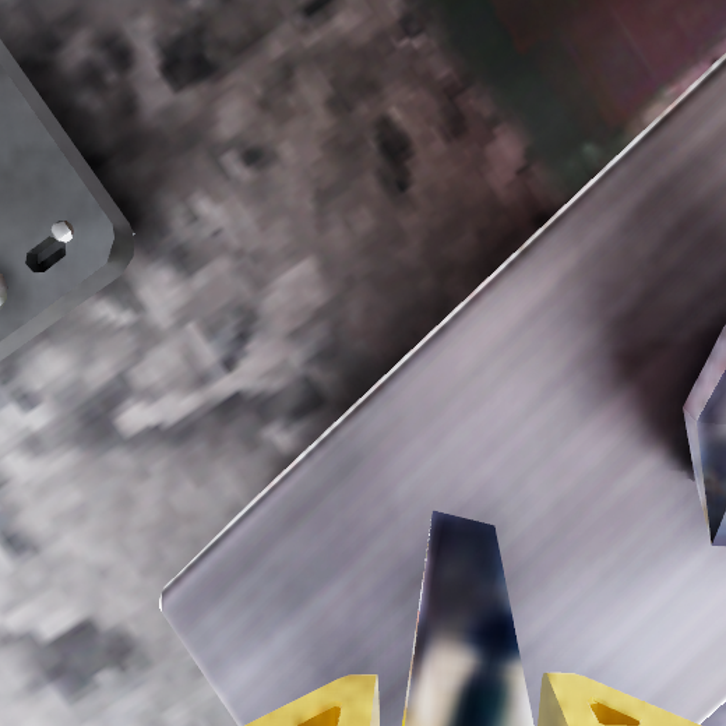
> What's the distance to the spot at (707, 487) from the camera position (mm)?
Estimated at 76 millimeters.
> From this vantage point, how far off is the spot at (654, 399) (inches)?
Somewhere near 3.7 inches.
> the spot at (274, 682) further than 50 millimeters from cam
yes
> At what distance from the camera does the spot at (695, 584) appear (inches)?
It's about 3.7 inches away.
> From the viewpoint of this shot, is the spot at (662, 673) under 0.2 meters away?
yes
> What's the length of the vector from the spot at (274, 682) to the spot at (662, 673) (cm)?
approx 6.5 centimeters
